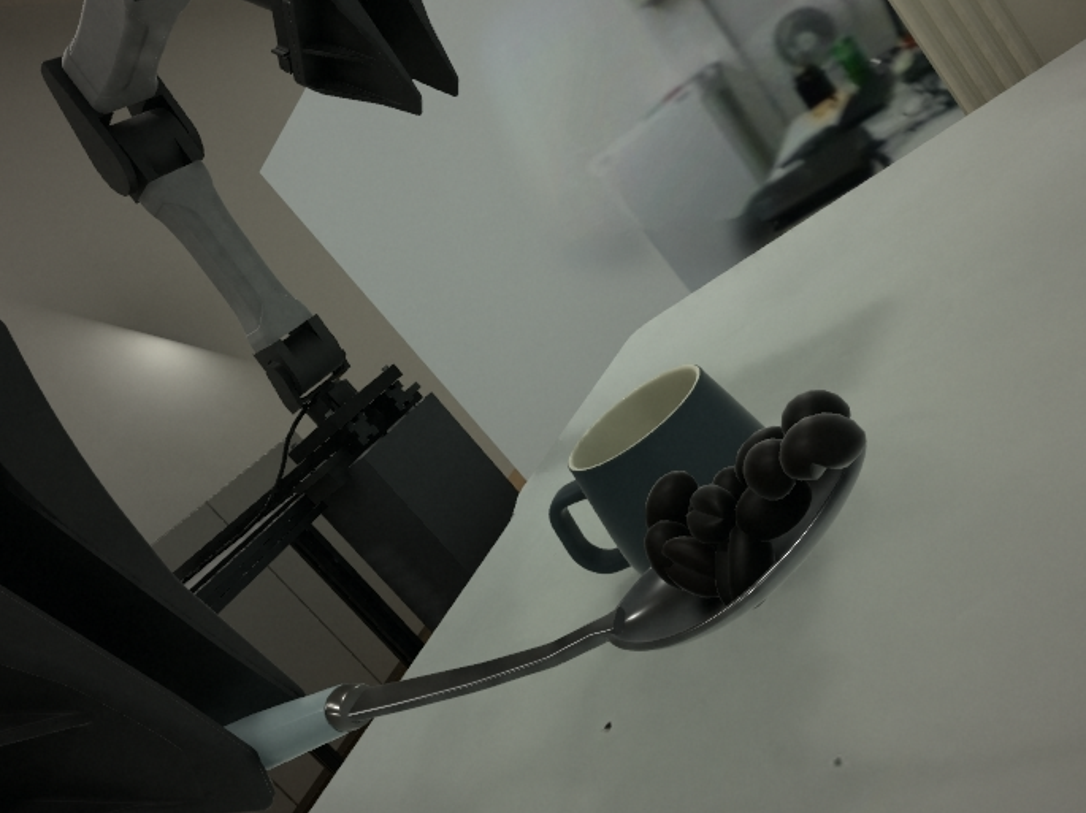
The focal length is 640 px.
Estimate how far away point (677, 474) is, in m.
0.092
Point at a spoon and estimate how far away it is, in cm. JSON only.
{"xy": [332, 718], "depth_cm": 11.1}
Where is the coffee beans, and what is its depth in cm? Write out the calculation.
Location: (663, 526)
Opposite edges: (661, 580), (675, 470)
Apparent size = sqrt((675 - 661)^2 + (580 - 470)^2) = 111 px
Actual size: about 1.5 cm
Distance = focal length * actual size / apparent size = 640 * 1.5 / 111 = 8.6 cm
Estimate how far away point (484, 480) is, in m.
0.777
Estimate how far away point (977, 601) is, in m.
0.207
